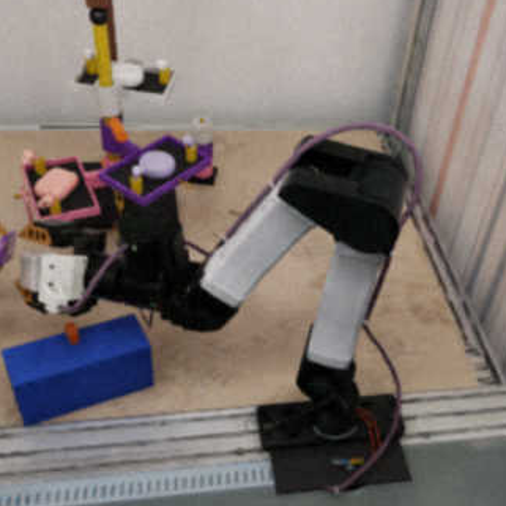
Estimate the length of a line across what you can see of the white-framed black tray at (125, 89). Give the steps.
Actual size ≈ 14.2 cm
Opposite edges: (69, 82), (170, 96)
Size in the image = √((170 - 69)² + (96 - 82)²) = 102 px
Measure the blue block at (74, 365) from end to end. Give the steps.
Actual size ≈ 17.8 cm
Opposite edges: (11, 386), (149, 342)
Size in the image = √((149 - 11)² + (386 - 342)²) = 145 px
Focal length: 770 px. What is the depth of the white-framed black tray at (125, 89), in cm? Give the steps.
Depth = focal length · actual size / size in the image = 770 · 14.2 / 102 = 107.2 cm
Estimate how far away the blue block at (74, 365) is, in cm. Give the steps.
Depth = focal length · actual size / size in the image = 770 · 17.8 / 145 = 94.5 cm
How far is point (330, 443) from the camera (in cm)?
103.6
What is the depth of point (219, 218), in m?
1.352
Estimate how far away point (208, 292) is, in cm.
88.4
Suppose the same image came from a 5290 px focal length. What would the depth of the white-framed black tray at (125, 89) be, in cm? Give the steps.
Depth = focal length · actual size / size in the image = 5290 · 14.2 / 102 = 736.5 cm
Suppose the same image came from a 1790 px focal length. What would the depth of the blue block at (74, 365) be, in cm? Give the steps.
Depth = focal length · actual size / size in the image = 1790 · 17.8 / 145 = 219.7 cm
